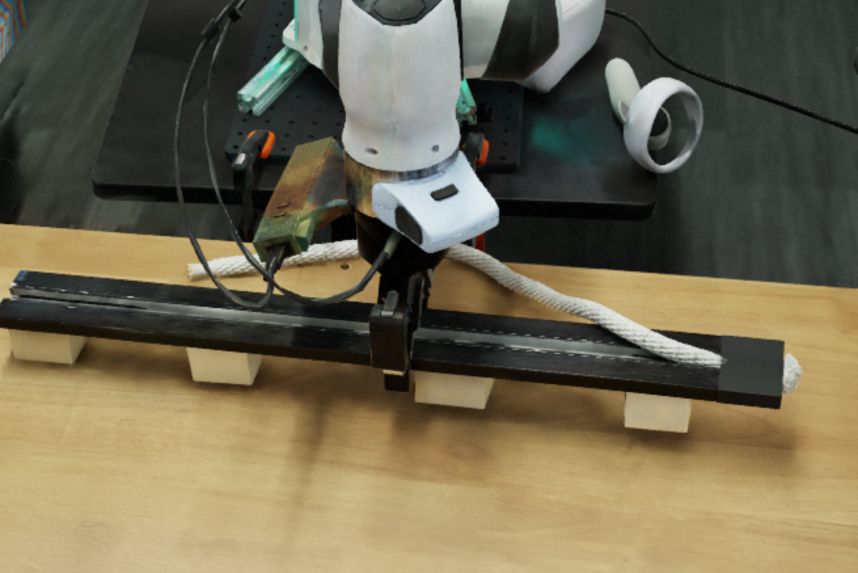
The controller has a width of 10 centimeters.
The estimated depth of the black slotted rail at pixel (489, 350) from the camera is 123 centimeters.
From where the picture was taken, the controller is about 148 centimeters away.
